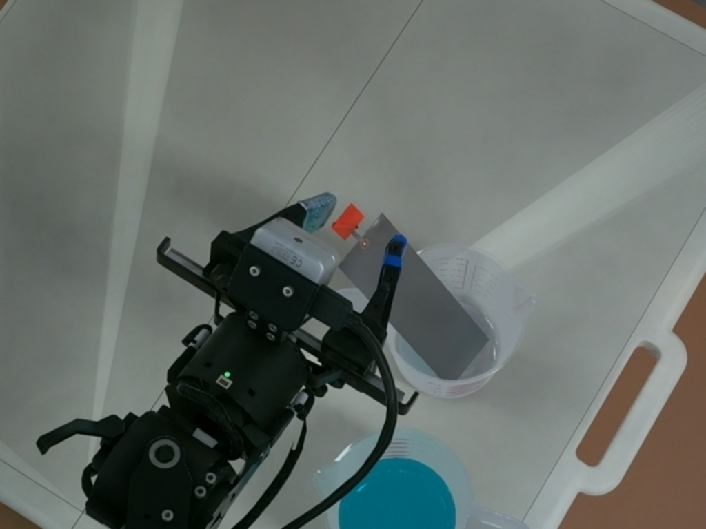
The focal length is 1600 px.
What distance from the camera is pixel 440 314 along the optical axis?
41.03 inches

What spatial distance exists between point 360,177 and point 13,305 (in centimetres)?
25.6

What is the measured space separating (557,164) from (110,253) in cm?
31.8

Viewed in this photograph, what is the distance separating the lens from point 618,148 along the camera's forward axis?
44.31 inches

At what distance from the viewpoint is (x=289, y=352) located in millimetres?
852

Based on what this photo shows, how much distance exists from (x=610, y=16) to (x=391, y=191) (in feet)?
0.680

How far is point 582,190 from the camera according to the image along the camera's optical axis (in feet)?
3.663

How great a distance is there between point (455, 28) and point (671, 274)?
0.774 feet

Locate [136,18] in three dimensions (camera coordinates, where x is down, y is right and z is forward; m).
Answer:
(-0.178, -0.157, 1.157)

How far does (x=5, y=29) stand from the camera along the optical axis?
45.45 inches

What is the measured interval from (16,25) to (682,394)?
1.978ft

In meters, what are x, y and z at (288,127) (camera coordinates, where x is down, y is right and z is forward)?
(-0.098, -0.046, 1.133)

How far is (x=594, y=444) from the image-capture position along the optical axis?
1.293 meters

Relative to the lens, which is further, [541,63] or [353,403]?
[541,63]

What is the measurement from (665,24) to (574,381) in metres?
0.275

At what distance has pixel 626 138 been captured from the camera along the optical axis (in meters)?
1.128

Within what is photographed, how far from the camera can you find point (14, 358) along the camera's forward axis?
108.4cm

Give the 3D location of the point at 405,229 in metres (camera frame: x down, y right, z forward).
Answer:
(-0.024, 0.036, 1.110)

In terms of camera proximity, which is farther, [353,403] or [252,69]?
[252,69]

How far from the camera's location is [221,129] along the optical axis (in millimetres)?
1133
